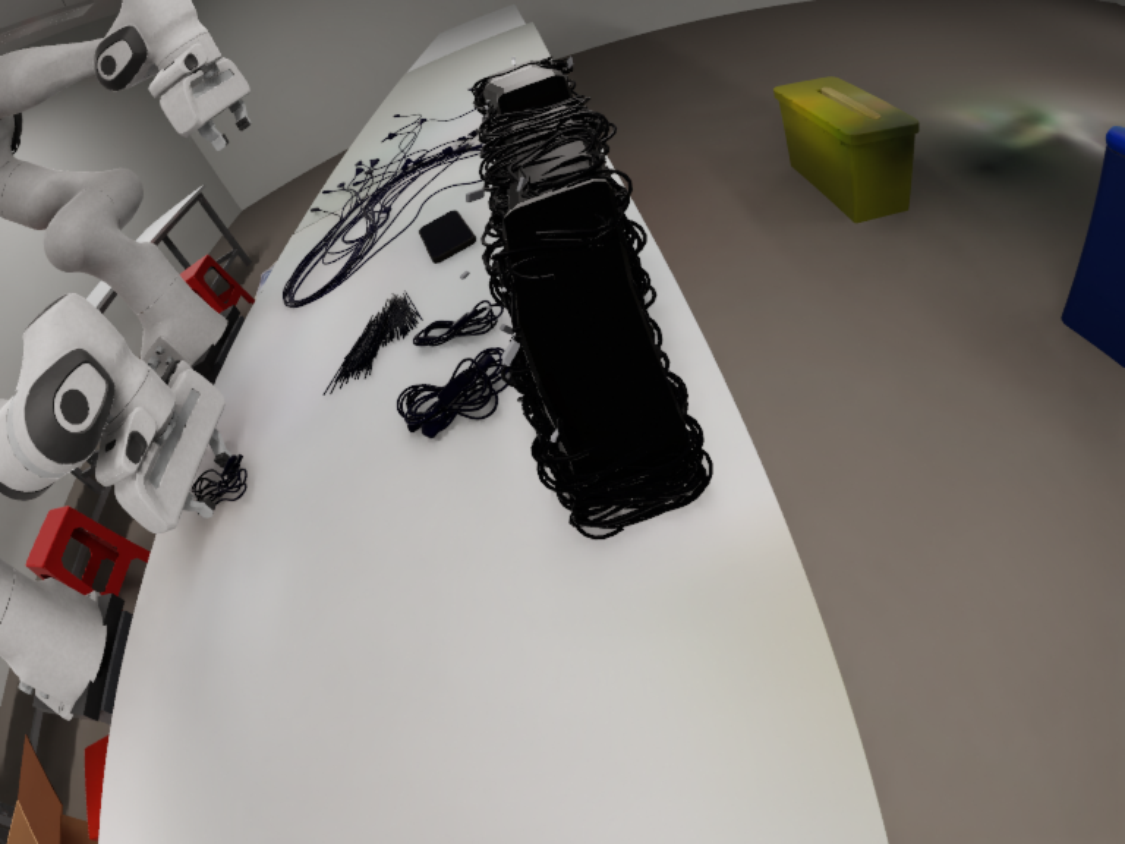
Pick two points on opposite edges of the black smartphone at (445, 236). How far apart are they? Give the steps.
Real size ≈ 7.0 cm
Endpoints: (426, 247), (467, 224)
Size in the image = √((467 − 426)² + (247 − 224)²) = 47 px
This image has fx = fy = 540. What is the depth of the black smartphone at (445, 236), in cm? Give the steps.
Distance from the camera = focal length × real size / size in the image = 540 × 7.0 / 47 = 80.4 cm
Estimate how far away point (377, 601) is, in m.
0.411
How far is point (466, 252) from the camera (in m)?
0.730
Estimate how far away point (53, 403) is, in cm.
31.7
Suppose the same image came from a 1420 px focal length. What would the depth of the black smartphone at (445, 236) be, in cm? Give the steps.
Distance from the camera = focal length × real size / size in the image = 1420 × 7.0 / 47 = 211.5 cm
